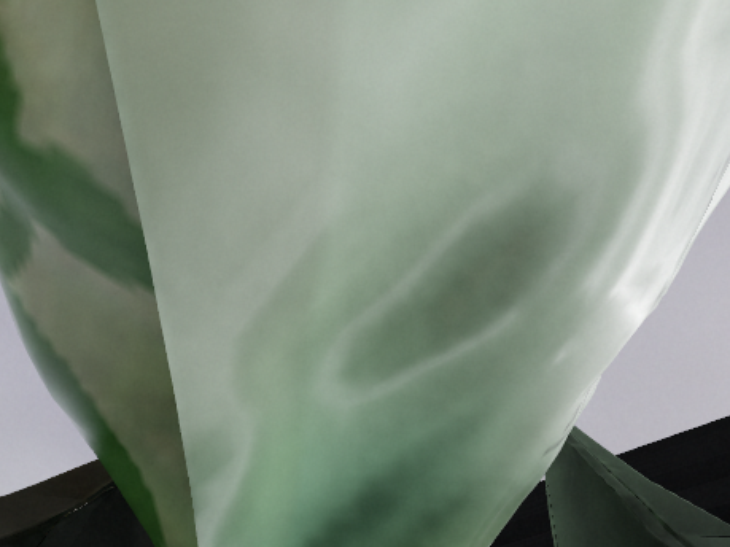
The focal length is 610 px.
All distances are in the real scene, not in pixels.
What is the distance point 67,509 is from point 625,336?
2.93 inches

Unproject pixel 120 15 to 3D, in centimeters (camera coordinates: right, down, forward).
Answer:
(-0.9, -0.9, 2.3)

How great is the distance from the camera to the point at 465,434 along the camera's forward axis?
6.1 cm

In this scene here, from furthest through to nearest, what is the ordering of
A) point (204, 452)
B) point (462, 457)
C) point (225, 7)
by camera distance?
point (462, 457) > point (204, 452) > point (225, 7)

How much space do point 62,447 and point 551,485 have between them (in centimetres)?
87.8

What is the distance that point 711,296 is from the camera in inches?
30.49

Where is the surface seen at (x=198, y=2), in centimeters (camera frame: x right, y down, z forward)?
(-0.6, -1.0, 2.3)

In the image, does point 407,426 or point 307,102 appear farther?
point 407,426

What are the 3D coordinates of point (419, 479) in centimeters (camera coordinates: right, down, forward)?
(0.6, 2.2, 6.5)

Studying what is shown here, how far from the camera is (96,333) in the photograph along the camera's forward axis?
6.2 cm

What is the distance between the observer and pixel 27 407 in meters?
0.850

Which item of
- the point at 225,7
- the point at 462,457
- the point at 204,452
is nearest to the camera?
the point at 225,7

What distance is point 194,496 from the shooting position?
0.161ft

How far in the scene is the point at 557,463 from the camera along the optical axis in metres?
0.133

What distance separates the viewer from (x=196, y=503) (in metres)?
0.050

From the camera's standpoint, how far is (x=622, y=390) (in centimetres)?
88.3

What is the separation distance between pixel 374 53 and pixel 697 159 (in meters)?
0.031

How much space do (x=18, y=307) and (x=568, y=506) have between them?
0.348ft

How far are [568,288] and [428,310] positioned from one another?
0.011 metres

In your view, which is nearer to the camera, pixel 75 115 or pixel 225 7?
pixel 225 7

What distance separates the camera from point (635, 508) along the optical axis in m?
0.091
